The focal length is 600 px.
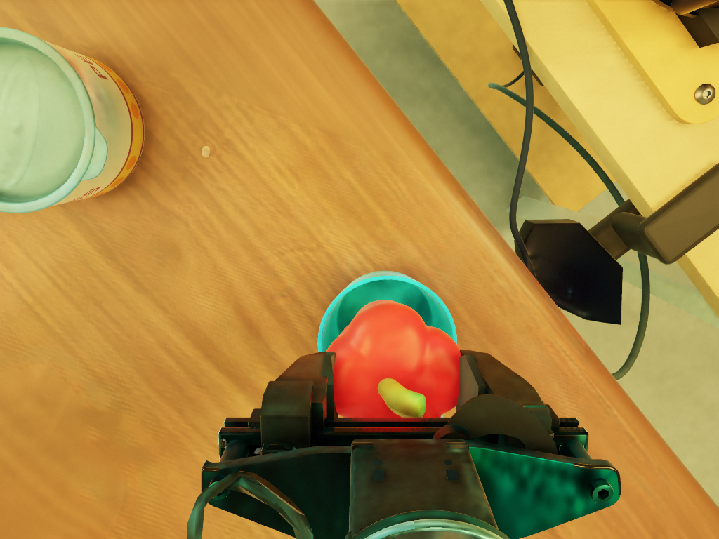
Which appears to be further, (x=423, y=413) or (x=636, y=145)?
(x=636, y=145)

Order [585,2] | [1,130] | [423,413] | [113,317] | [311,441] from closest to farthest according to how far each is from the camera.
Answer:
1. [311,441]
2. [423,413]
3. [1,130]
4. [585,2]
5. [113,317]

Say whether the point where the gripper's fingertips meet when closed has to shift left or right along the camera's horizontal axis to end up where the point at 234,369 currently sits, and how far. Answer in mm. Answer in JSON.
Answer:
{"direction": "left", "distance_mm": 72}

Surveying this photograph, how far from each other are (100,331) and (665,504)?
29.1 centimetres

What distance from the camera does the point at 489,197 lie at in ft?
3.17

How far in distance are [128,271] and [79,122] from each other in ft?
0.26

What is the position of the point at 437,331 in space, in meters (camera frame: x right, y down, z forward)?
(0.026, 0.021, 0.200)

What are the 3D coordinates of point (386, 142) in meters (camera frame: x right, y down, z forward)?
(0.012, -0.056, 0.265)

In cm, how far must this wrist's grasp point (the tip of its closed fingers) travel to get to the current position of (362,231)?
8.8

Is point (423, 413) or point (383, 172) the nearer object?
point (423, 413)

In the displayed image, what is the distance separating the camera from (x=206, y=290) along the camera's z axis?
27.8 centimetres

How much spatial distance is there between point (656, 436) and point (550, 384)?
0.202ft

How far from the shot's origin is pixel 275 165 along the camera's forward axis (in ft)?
0.88

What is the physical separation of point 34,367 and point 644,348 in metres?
0.97

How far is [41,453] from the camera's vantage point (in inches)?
11.63

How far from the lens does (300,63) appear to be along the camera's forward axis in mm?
258

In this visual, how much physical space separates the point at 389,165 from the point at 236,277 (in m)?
0.09

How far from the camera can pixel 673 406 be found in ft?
3.40

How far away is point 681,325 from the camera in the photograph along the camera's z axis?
1.01 meters

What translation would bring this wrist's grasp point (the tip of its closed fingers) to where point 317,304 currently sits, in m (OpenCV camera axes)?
(-0.032, -0.021, 0.075)

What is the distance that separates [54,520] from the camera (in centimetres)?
30.3

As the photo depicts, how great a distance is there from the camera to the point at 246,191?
0.27 metres

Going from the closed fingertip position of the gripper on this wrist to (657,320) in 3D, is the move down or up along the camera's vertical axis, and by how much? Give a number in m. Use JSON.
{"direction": "down", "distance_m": 0.048}

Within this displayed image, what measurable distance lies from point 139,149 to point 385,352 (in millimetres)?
148

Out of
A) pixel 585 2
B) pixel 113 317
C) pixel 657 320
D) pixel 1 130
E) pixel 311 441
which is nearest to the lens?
pixel 311 441

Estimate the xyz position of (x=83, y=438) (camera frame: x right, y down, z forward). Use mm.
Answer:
(-136, 83, 294)

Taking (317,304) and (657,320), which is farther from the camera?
(657,320)
